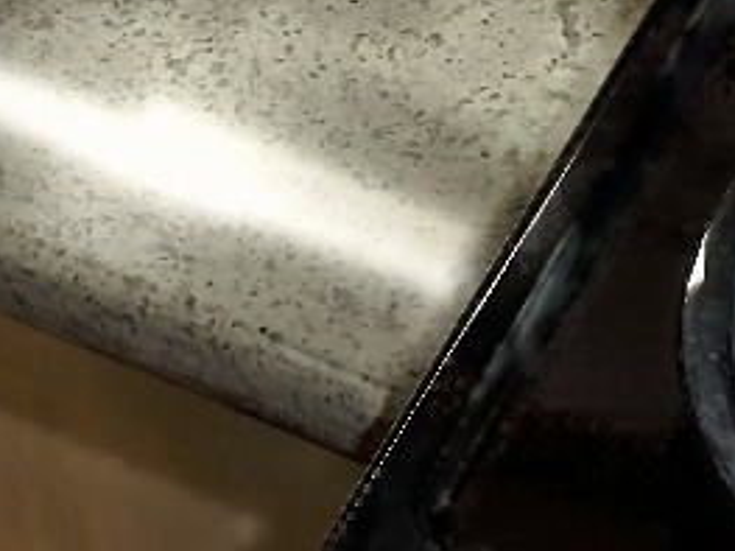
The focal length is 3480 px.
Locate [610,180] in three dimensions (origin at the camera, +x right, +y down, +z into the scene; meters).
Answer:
(0.074, -0.029, 1.060)

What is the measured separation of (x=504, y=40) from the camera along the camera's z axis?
1.171m

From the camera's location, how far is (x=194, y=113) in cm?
114.9

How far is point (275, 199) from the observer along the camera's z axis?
3.702 ft

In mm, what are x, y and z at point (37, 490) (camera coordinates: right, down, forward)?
(-121, 79, 1284)

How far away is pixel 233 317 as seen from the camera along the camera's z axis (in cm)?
110.0

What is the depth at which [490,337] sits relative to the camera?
40.16 inches

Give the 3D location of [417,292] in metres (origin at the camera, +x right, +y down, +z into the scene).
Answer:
(0.016, 0.005, 1.107)

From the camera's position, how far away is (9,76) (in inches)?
45.55

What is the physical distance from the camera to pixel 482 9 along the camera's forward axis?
117.9 centimetres

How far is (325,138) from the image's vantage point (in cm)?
114.4

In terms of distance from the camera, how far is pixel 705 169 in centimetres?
107.5
